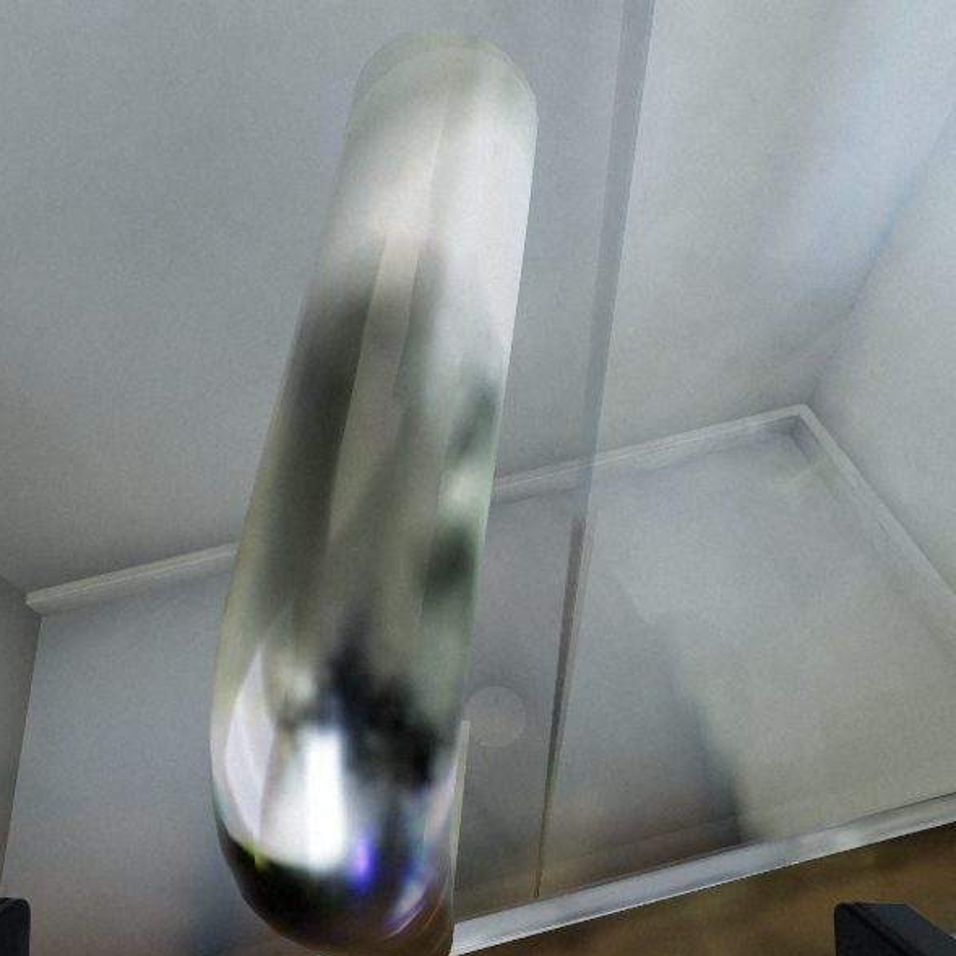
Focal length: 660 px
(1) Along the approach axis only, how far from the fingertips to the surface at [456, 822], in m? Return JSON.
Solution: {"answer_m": 0.131}
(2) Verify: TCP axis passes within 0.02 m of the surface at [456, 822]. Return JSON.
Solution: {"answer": false}
